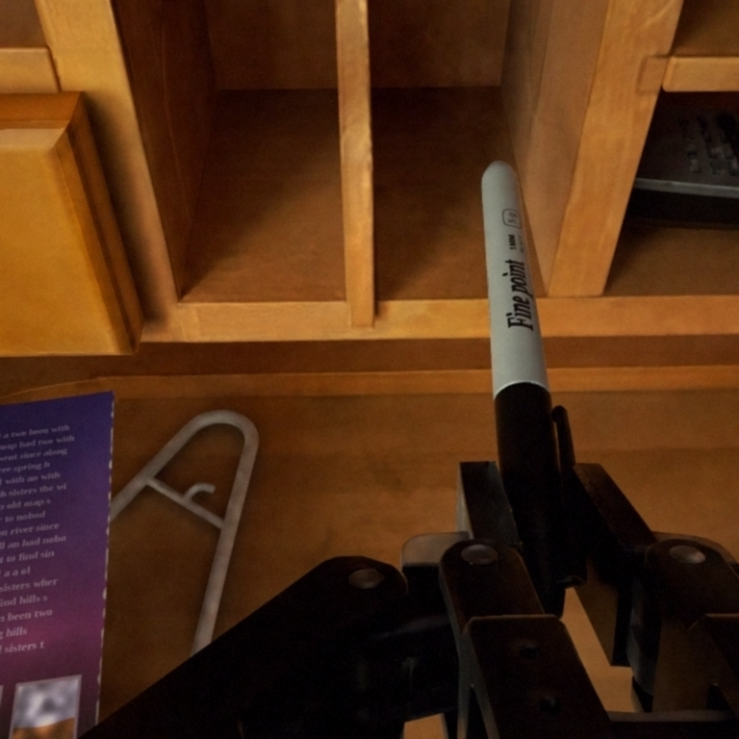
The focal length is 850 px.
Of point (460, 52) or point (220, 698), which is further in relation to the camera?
point (460, 52)

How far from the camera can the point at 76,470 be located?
28.4cm

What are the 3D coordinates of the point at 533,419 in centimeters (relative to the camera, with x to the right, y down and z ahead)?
(3.3, 1.0, 17.0)

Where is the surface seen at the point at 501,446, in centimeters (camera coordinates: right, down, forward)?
(2.7, 1.6, 17.0)

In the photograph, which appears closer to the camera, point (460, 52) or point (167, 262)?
point (167, 262)

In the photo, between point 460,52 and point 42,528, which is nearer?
point 42,528

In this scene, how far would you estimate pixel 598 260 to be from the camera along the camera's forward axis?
26.5cm

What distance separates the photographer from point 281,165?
1.077 ft

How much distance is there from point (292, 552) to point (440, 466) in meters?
0.087

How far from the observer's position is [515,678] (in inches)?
3.46

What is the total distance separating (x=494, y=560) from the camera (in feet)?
0.396

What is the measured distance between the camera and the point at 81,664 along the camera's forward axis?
23.9 centimetres

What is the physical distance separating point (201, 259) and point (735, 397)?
308 millimetres

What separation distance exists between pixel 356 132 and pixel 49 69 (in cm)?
7.9

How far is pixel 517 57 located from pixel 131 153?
0.540ft

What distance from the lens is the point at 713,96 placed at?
36.0 cm

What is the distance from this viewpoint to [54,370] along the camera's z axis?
44.6 centimetres
